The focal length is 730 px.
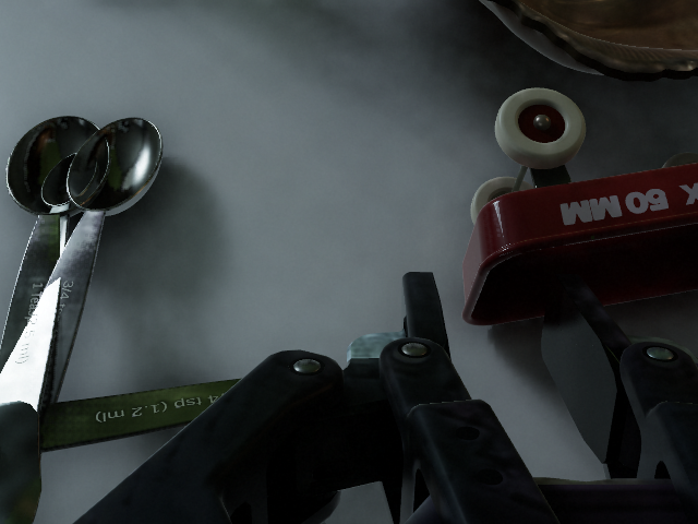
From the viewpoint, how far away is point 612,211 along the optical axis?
0.530 ft

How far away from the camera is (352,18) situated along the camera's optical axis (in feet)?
0.927

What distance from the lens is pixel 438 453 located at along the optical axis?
0.091 meters

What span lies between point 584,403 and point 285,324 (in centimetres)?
9.1

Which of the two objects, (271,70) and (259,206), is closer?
(259,206)

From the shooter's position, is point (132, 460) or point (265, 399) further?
point (132, 460)

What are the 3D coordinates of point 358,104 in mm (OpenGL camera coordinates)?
(3, 55, -255)

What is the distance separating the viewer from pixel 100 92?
0.865 feet

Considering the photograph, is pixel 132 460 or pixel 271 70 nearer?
pixel 132 460

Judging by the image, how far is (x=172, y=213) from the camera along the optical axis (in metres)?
0.230

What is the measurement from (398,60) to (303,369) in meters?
0.178

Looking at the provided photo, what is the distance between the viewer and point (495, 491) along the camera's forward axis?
0.275ft

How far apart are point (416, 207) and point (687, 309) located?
3.30 inches

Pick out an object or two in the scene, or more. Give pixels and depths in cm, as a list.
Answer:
- toy cart [682, 249]: 20.6 cm

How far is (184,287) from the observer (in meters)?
0.214

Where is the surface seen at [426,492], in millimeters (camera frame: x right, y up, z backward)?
(11, -32, -101)

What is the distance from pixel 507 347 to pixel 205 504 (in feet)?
0.414

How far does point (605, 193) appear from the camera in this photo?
16.5 centimetres
